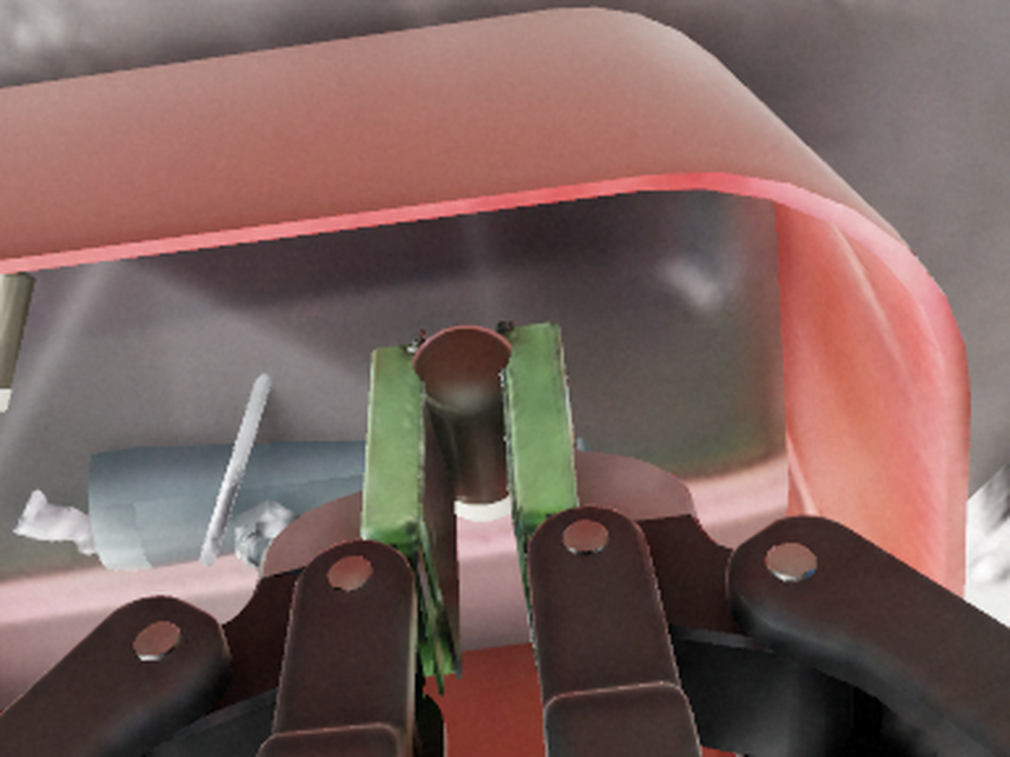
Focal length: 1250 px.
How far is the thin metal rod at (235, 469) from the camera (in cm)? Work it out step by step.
True size ≈ 3.1 cm
Edges: (205, 566), (266, 373)
Size in the image = √((266 − 205)² + (566 − 373)²) = 202 px
Depth = focal length × true size ÷ size in the image = 1250 × 3.1 ÷ 202 = 19.2 cm
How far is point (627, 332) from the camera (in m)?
0.193
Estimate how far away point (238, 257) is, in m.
0.185
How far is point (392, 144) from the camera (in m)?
0.141
